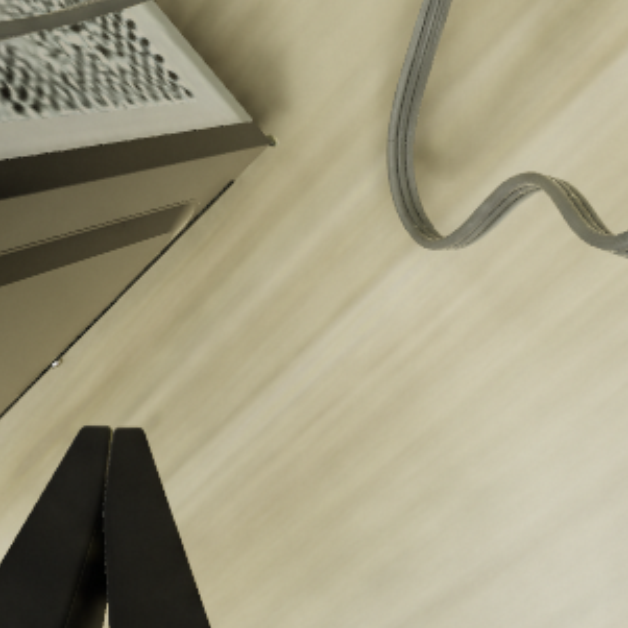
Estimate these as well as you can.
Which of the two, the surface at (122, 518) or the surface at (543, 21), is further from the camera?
surface at (543, 21)

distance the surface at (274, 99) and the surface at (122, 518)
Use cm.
30.1

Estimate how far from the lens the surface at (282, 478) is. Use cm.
43.7

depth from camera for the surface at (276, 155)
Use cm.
39.9

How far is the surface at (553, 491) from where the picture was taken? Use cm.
38.9

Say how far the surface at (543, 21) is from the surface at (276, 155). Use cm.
11.9

